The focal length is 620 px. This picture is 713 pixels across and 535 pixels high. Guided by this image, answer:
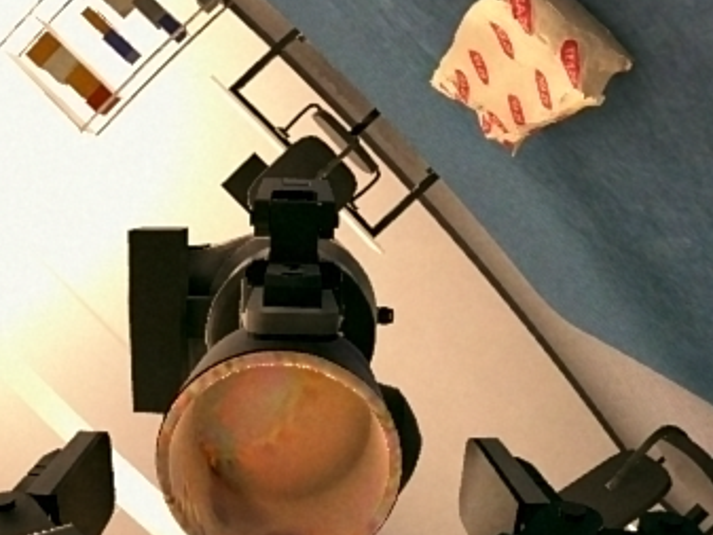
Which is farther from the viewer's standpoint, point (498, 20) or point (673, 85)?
point (498, 20)

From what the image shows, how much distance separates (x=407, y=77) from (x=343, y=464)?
1.517 feet

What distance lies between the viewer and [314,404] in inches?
6.73

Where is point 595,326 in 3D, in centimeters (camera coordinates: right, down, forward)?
(27.6, 6.2, 67.9)

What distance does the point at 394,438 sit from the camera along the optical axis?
0.445ft

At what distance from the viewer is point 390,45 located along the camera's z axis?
20.83 inches

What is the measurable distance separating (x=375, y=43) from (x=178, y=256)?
361mm

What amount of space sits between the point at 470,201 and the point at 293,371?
0.62 metres

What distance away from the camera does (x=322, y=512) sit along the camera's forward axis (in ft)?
0.53

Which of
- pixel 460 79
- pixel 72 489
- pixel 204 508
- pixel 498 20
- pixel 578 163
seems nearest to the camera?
pixel 72 489

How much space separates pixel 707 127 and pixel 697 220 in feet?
0.27

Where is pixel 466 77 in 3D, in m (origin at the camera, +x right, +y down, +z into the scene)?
(0.064, -0.110, 0.344)

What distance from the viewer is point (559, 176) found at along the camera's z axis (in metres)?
0.45

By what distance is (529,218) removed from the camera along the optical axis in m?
0.60

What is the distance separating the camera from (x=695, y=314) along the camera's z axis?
1.299ft

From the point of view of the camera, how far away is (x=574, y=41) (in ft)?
0.81

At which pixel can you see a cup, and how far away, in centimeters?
(233,449), 17.0 centimeters

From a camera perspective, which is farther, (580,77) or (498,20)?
(498,20)
